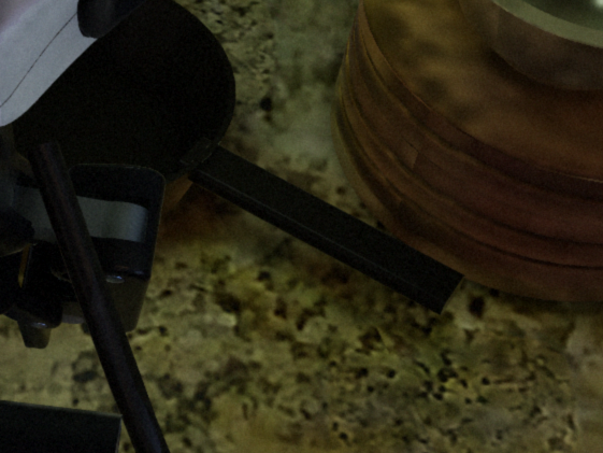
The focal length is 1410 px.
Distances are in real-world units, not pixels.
distance from pixel x=431, y=223 to pixel x=115, y=291 ... 11 in
estimated 3D distance, the round wooden board located at x=512, y=266 to pixel x=106, y=386 ... 7 in
distance camera to the round wooden board located at x=512, y=266 ... 23 in
pixel x=436, y=293 to pixel x=8, y=152 dist ... 11 in
pixel x=8, y=152 z-depth ... 12 in
pixel x=431, y=223 depth estimate ... 24 in
